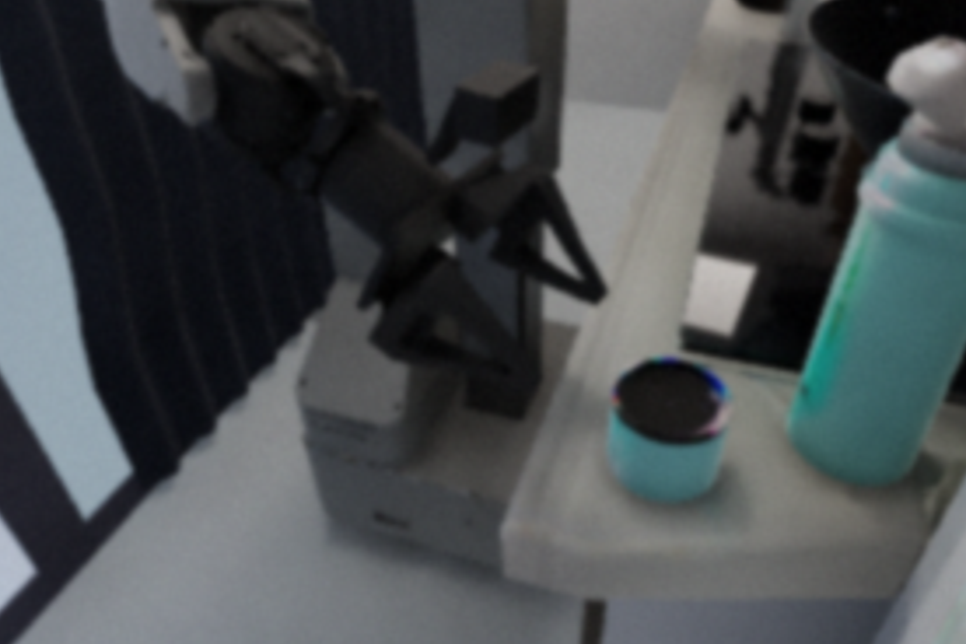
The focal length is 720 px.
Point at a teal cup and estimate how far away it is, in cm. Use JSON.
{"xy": [666, 463], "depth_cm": 36.4}
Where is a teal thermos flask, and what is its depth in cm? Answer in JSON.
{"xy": [915, 253], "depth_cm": 31.3}
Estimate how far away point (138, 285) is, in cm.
135.0
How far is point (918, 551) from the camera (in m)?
0.365
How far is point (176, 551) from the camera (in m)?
1.388
